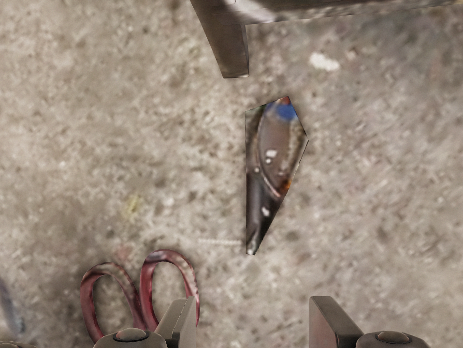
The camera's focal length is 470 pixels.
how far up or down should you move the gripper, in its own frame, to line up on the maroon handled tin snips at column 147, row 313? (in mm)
Shift 55 millimeters down.
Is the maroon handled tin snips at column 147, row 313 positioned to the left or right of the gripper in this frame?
Left, I think.
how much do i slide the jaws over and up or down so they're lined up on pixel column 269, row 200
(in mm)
Move 20 millimeters right and 32 millimeters up.
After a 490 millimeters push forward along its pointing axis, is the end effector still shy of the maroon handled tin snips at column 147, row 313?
nope
